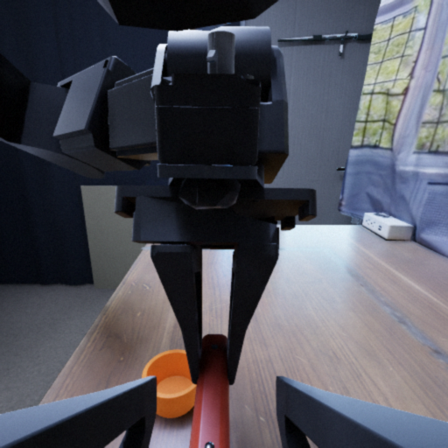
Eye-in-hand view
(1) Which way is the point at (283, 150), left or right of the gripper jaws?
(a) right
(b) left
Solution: (a) right
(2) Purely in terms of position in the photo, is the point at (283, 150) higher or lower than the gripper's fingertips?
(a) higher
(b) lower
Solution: (a) higher
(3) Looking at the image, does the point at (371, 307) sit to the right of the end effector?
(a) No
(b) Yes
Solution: (b) Yes
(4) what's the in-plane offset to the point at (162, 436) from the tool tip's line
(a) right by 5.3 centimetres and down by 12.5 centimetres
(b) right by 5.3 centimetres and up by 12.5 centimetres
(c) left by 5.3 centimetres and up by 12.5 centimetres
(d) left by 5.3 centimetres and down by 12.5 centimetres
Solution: (d) left by 5.3 centimetres and down by 12.5 centimetres
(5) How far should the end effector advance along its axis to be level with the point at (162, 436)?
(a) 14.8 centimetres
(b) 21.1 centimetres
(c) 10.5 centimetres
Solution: (a) 14.8 centimetres
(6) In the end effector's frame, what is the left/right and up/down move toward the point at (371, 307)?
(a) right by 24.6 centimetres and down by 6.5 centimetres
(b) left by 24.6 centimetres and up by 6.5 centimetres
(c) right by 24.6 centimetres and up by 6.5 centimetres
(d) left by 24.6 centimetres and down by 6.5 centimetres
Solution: (a) right by 24.6 centimetres and down by 6.5 centimetres
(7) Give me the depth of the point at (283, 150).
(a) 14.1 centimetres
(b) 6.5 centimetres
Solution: (a) 14.1 centimetres
